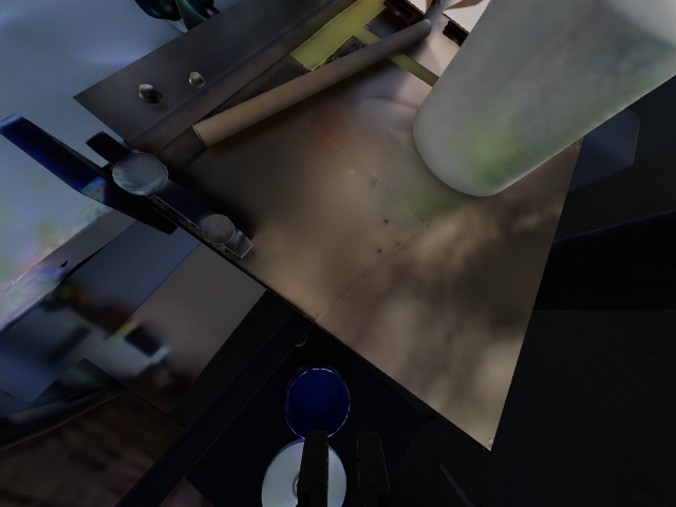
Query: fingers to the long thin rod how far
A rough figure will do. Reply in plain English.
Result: The long thin rod is 0.21 metres away.
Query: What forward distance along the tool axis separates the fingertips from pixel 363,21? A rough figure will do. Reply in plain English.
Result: 0.19 metres more.
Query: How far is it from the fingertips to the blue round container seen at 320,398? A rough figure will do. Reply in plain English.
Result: That's about 0.42 metres.
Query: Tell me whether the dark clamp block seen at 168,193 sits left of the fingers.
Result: yes
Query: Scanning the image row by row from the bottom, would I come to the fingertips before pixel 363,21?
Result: Yes.
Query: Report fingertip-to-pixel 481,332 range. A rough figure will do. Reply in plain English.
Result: I estimate 0.11 metres.
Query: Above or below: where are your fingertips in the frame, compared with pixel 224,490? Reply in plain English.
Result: In the frame, the fingertips are above pixel 224,490.
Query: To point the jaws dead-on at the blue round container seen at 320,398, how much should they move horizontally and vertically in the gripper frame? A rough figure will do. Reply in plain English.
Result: You'd move 0.04 metres left and 0.32 metres down.
